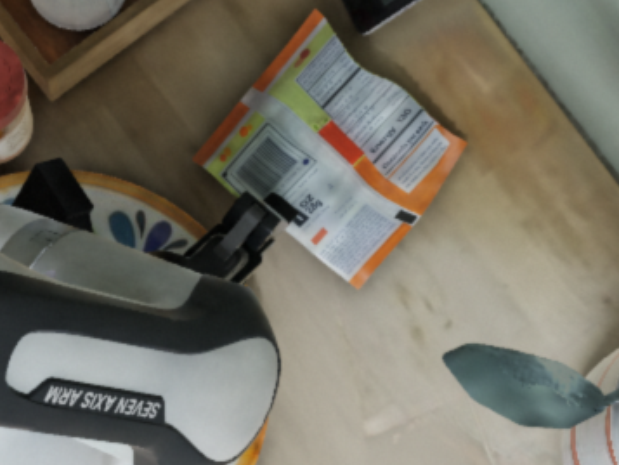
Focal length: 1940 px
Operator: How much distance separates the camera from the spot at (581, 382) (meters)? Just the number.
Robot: 1.02
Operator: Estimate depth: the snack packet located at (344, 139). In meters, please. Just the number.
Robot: 1.22
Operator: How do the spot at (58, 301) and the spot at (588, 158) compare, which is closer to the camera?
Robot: spot at (58, 301)
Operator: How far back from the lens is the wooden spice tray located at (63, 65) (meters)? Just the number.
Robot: 1.19
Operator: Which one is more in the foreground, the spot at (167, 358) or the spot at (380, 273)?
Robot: spot at (167, 358)
